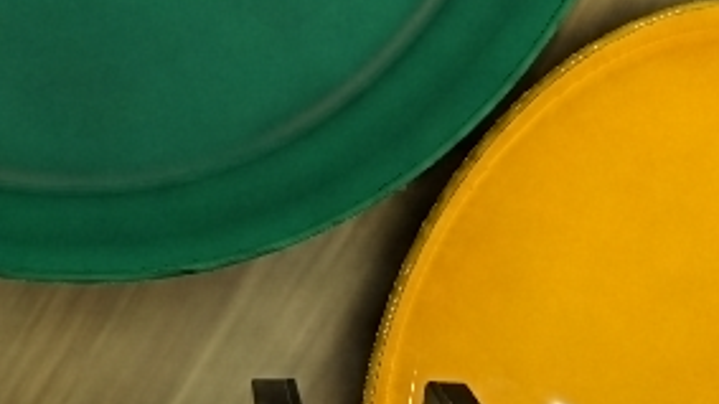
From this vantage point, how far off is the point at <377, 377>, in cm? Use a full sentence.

The point at <377, 377> appears at a camera distance of 20.1 cm.

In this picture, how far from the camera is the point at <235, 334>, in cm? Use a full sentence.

Looking through the camera, the point at <235, 334> is about 19.2 cm away.

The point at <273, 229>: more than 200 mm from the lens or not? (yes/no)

no

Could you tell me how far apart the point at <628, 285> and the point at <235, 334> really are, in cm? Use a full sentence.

Measured in 3D, the distance from the point at <628, 285> to the point at <235, 334> is 10.2 cm.

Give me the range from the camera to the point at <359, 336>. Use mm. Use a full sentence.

The estimated depth of the point at <359, 336> from the camera is 208 mm.

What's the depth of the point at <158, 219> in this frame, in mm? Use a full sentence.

The range from the camera to the point at <158, 219> is 153 mm.

